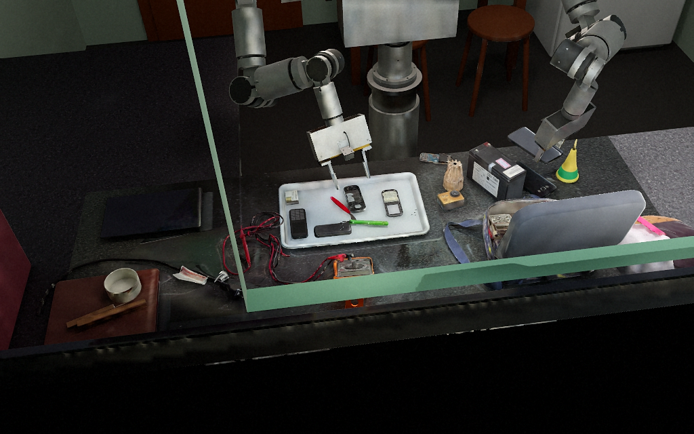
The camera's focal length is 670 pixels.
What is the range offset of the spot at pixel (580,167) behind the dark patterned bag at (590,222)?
My estimate is 46 cm.
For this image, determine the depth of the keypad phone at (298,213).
178 cm from the camera.
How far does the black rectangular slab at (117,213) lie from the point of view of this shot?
About 180 cm from the camera.
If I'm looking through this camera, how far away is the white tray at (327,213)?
The camera is 180 cm from the white tray at (327,213).
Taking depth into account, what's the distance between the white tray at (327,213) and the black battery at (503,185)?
Estimated: 47 cm.
